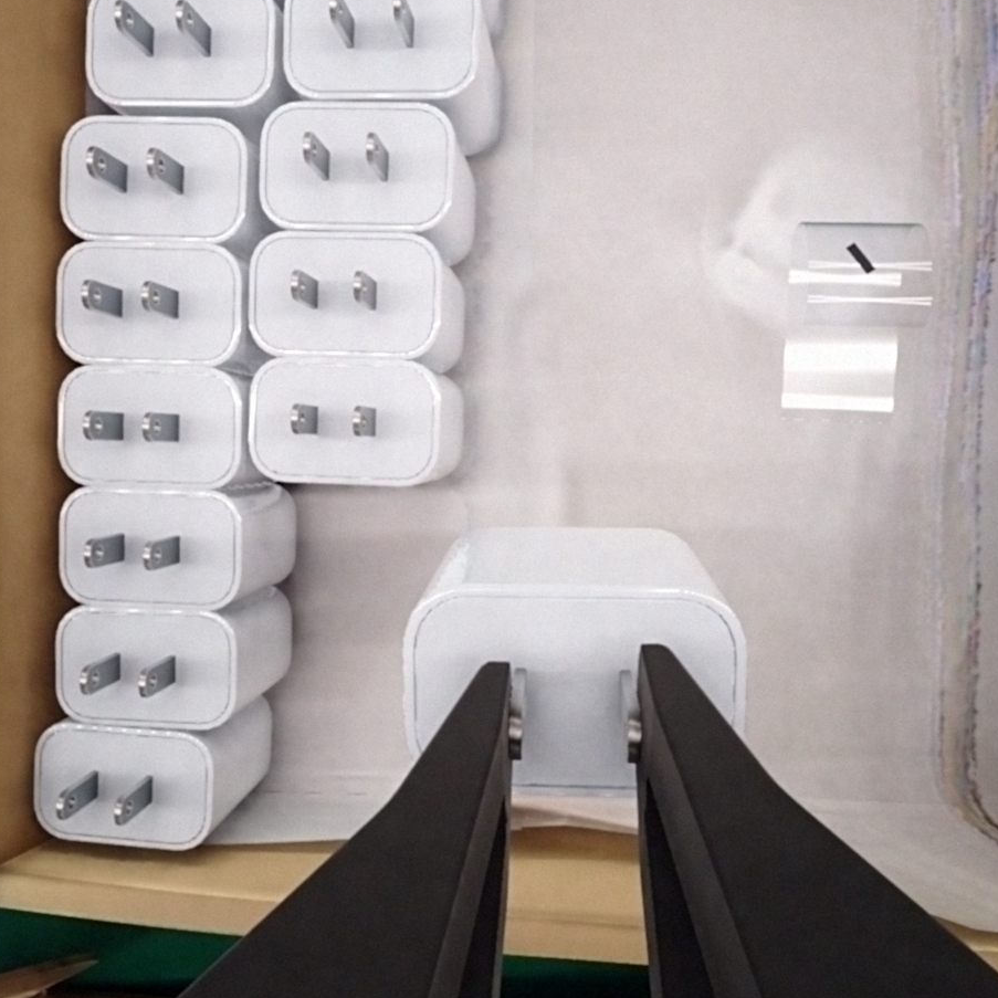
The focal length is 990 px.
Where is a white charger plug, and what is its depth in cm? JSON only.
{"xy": [338, 308], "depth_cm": 21.2}
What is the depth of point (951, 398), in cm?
24.2
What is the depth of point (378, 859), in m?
0.073
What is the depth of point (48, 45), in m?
0.218
